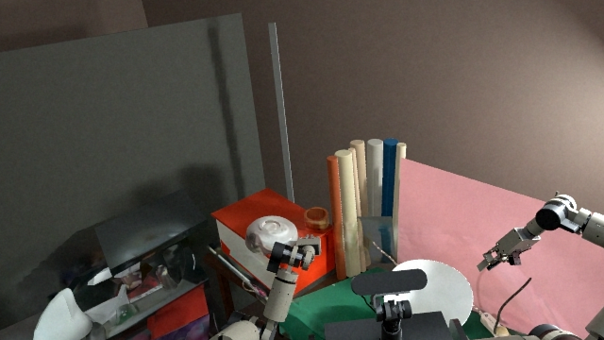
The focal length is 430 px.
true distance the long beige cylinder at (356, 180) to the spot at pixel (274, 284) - 0.52m
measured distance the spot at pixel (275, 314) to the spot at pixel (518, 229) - 0.73m
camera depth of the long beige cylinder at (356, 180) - 1.60m
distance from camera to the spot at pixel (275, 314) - 1.26m
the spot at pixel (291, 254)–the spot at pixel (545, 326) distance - 0.69m
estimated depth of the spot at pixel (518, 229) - 1.17m
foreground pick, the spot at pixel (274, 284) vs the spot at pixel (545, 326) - The spot at pixel (545, 326)
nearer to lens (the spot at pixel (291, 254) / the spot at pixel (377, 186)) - The spot at pixel (291, 254)
